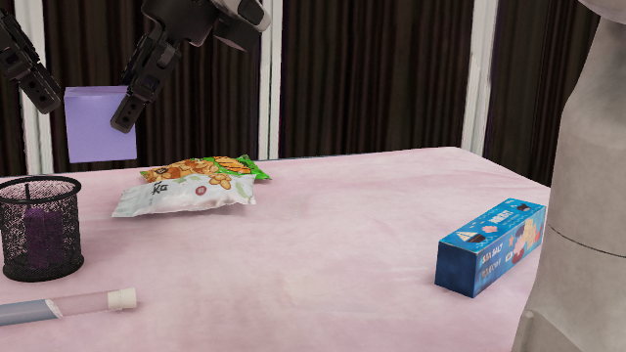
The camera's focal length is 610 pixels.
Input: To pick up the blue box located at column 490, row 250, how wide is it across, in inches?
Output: ~2.9in
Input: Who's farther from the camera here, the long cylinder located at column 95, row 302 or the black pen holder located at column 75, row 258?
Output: the black pen holder
